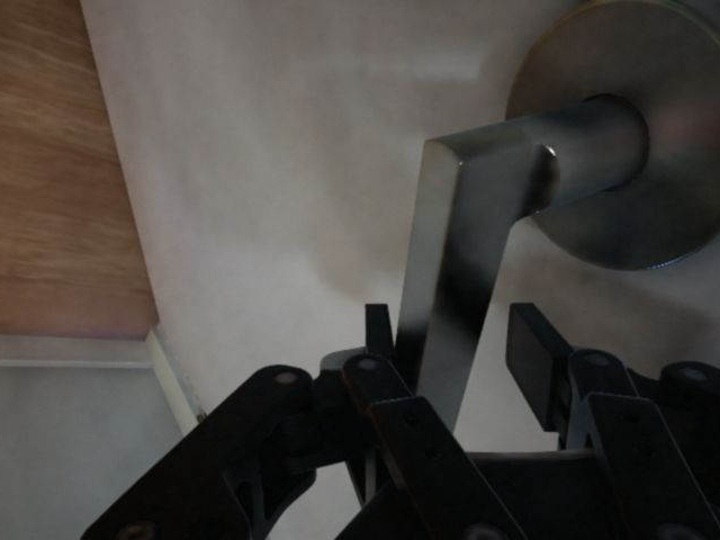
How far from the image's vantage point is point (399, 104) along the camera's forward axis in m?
0.215

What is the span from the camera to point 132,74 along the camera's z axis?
0.643 m

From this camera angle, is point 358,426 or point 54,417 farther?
point 54,417

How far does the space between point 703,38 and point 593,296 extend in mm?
77

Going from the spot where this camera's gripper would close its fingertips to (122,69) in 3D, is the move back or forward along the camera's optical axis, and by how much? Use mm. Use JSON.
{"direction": "forward", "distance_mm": 515}

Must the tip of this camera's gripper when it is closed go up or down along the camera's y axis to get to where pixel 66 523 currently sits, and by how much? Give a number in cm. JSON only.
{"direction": "down", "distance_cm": 34.5}

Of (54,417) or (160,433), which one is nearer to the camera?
(54,417)

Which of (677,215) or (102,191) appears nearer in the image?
(677,215)

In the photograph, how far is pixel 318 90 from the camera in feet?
0.877

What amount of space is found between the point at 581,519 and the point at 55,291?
114.9cm

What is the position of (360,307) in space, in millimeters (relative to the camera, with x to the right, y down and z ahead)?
(0, 21, 302)

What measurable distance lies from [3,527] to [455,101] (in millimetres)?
842

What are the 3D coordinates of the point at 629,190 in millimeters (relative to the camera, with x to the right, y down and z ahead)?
(65, -19, 131)

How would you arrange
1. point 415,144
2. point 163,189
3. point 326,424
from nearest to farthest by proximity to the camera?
point 326,424 → point 415,144 → point 163,189

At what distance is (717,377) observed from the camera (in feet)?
0.384

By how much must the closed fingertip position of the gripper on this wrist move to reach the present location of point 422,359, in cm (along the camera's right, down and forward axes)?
(-1.2, 0.2, -3.9)

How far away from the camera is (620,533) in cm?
7.7

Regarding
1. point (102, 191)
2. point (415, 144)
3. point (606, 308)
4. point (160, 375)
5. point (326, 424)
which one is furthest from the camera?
point (160, 375)

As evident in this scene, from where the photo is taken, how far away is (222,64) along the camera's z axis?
37.2 centimetres

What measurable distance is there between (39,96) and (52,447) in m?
0.575

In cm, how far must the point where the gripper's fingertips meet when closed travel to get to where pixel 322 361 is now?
5.1

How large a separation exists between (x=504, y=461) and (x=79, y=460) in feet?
3.116

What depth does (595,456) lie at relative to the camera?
9.6 centimetres

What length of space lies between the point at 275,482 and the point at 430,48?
0.496 feet

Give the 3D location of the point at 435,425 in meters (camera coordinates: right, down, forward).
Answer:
(0.013, 0.027, 0.093)

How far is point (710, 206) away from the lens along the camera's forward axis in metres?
0.117

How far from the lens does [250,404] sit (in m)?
0.108
